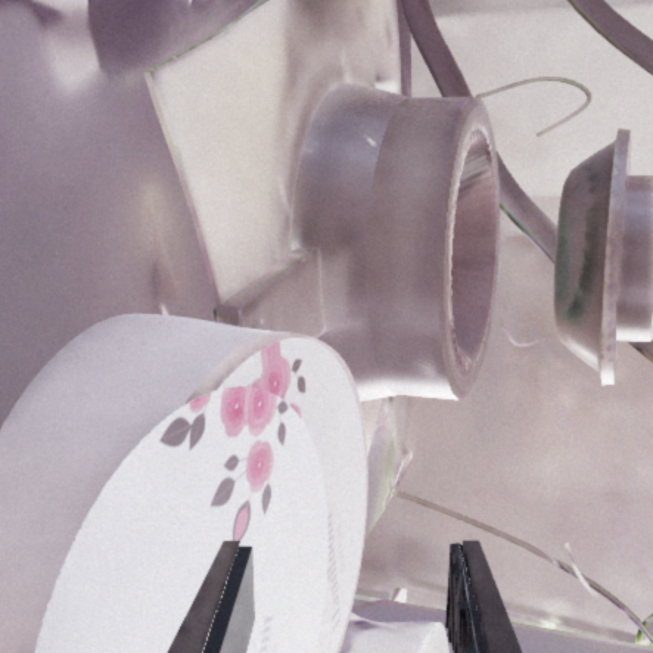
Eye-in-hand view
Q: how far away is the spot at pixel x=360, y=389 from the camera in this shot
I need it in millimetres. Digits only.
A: 546
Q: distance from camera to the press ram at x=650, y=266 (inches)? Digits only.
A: 18.4
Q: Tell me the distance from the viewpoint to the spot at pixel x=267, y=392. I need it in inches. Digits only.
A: 13.2
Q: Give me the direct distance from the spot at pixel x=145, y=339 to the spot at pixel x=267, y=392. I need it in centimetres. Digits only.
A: 5.5
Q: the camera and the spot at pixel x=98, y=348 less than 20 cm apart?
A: No
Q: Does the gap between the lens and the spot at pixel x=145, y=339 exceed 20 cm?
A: Yes
